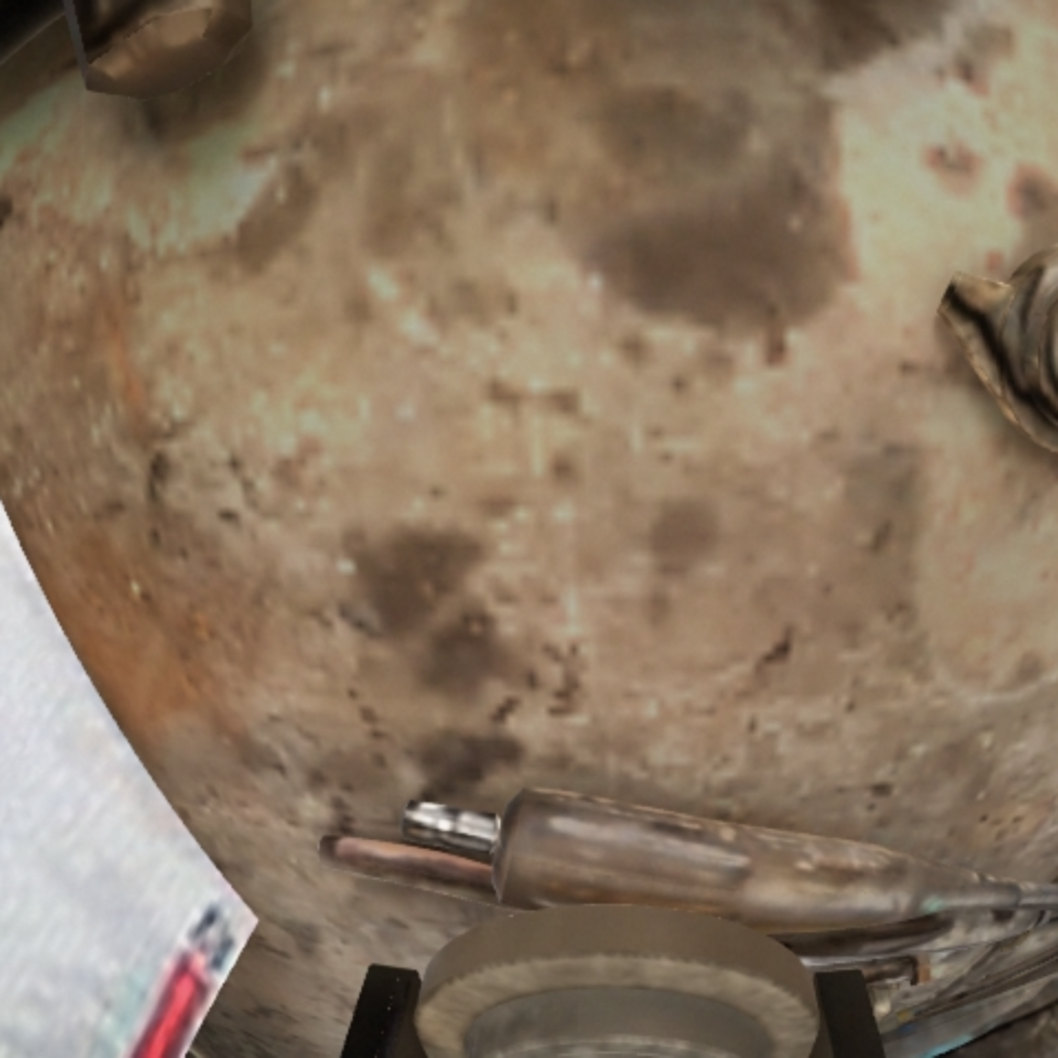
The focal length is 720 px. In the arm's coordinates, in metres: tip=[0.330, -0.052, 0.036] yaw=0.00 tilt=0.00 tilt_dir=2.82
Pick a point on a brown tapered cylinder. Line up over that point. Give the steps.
Brown tapered cylinder: pixel (554, 847)
Where the gripper would land: (624, 697)
Error right in the picture ≈ -0.016 m
Error up in the picture ≈ -0.024 m
Picture right, in the arm's axes = (cos(yaw), sin(yaw)) = (cos(0.00), sin(0.00)) = (1.000, 0.000)
Picture up, in the arm's axes = (-sin(yaw), cos(yaw)) = (0.000, 1.000)
Move = error right × picture right + error up × picture up = -0.016 × (1.000, 0.000) + (-0.024) × (0.000, 1.000) = (-0.016, -0.024) m
Target = tip + move = (0.330, -0.052) + (-0.016, -0.024) = (0.314, -0.076) m
Length of the move = √((-0.016)² + (-0.024)²) = 0.029 m
Lined up before moving (within 0.02 m)? 0.029 ≥ 0.02, so no
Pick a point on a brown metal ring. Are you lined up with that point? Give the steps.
Brown metal ring: pixel (1030, 375)
Where the gripper would land: (624, 697)
Error right in the picture ≈ 0.083 m
Error up in the picture ≈ 0.081 m
Picture right, in the arm's axes = (cos(yaw), sin(yaw)) = (cos(0.00), sin(0.00)) = (1.000, 0.000)
Picture up, in the arm's axes = (-sin(yaw), cos(yaw)) = (0.000, 1.000)
Move = error right × picture right + error up × picture up = 0.083 × (1.000, 0.000) + 0.081 × (0.000, 1.000) = (0.083, 0.081) m
Target = tip + move = (0.330, -0.052) + (0.083, 0.081) = (0.413, 0.029) m
Length of the move = √(0.083² + 0.081²) = 0.116 m
Lined up (within 0.02 m)? 0.116 ≥ 0.02, so no
